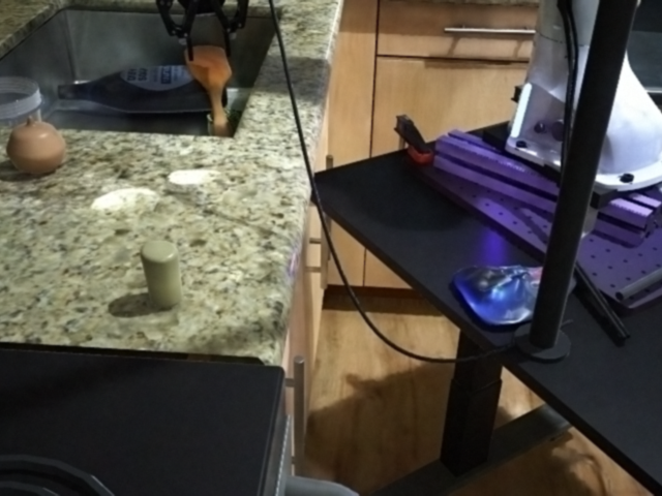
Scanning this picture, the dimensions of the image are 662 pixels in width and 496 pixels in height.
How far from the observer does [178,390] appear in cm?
52.4

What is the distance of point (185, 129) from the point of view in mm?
1265

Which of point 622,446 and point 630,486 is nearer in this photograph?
point 622,446

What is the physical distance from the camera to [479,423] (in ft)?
4.58

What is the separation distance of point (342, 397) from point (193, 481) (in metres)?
1.29

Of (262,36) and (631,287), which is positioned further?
(262,36)

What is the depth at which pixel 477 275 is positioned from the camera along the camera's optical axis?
836 mm

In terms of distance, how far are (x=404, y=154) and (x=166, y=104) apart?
43.0cm

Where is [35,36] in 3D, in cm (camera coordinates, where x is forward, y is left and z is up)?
(124.0, 47.6, 34.1)

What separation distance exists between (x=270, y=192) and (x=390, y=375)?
3.582 feet

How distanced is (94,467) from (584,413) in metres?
0.43

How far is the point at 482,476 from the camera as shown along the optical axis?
5.081ft

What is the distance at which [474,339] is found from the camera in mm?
792

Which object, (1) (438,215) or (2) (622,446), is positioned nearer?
(2) (622,446)

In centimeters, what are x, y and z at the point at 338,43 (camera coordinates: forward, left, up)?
(157.8, -1.6, 42.0)

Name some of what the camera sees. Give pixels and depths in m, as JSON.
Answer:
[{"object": "small beige cylinder", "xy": [157, 257], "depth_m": 0.591}, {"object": "onion", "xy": [38, 138], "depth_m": 0.775}, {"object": "brown wooden spatula", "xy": [213, 58], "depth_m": 1.333}]

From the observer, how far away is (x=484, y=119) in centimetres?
164.5

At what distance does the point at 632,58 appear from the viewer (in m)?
1.74
